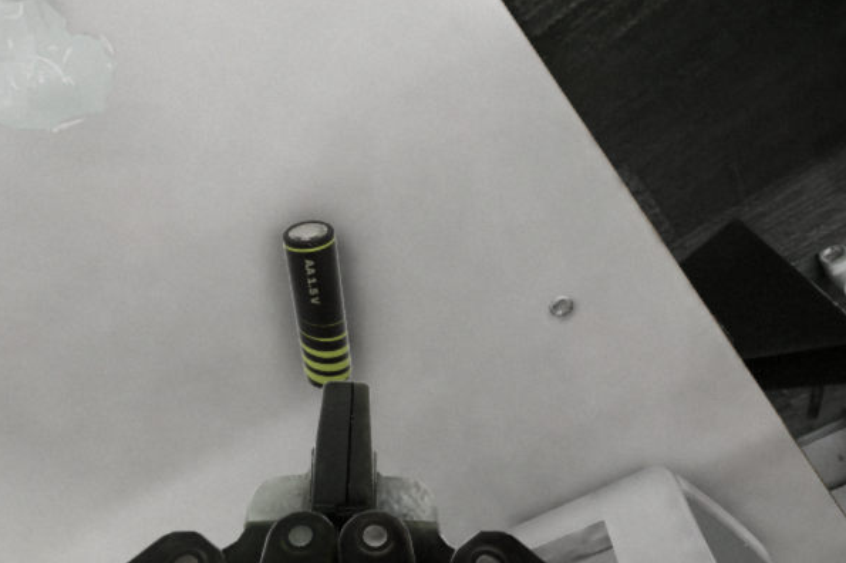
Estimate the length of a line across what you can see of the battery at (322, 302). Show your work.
True span ≈ 1.4 cm
Edges: (294, 307), (342, 299)
Span in the image = √((342 - 294)² + (307 - 299)²) = 49 px
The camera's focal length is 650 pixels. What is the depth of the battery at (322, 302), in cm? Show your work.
Depth = focal length · true span / span in the image = 650 · 1.4 / 49 = 18.6 cm
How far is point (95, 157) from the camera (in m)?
0.174
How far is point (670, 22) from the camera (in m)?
0.941
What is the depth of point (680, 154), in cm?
103.9
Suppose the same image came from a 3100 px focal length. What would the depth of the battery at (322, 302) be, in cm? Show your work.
Depth = focal length · true span / span in the image = 3100 · 1.4 / 49 = 88.6 cm
